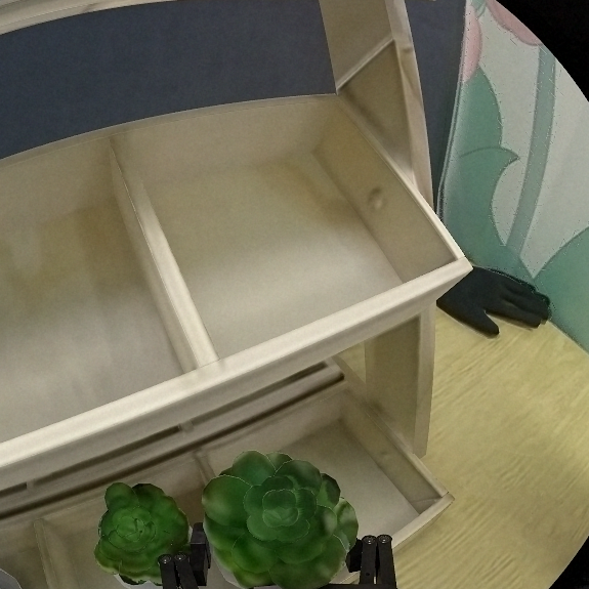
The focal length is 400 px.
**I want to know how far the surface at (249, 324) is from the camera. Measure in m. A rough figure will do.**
0.18 meters

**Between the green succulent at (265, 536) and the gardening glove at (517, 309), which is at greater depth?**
The gardening glove

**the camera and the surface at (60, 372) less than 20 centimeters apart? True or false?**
True

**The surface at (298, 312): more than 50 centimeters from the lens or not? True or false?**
False

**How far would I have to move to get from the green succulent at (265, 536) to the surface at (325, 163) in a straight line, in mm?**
210 millimeters

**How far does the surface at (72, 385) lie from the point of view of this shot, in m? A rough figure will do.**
0.15 meters

